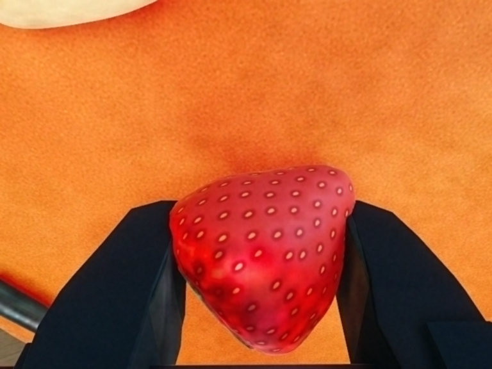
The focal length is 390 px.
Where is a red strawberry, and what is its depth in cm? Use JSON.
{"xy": [287, 241], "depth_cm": 7.2}
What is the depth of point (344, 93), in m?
0.106
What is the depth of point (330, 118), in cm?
11.0
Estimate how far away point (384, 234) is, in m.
0.078
